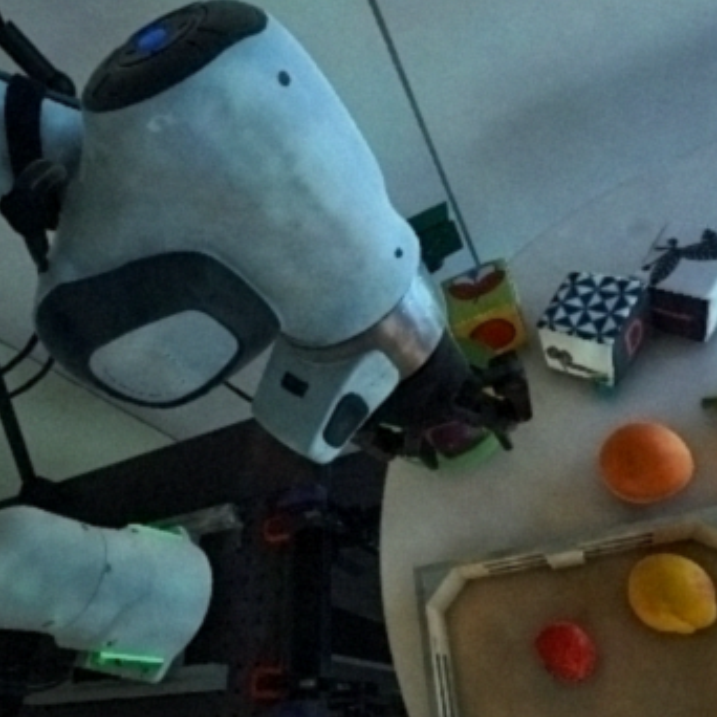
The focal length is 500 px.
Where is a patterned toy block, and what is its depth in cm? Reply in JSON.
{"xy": [596, 313], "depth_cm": 49.2}
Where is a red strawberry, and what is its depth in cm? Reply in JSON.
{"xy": [571, 655], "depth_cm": 40.2}
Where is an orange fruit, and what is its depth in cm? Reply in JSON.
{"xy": [634, 460], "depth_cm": 42.8}
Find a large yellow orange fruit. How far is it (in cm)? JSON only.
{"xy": [680, 583], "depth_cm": 37.8}
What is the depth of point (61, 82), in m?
0.567
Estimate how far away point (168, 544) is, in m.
0.613
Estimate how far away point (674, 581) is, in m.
0.380
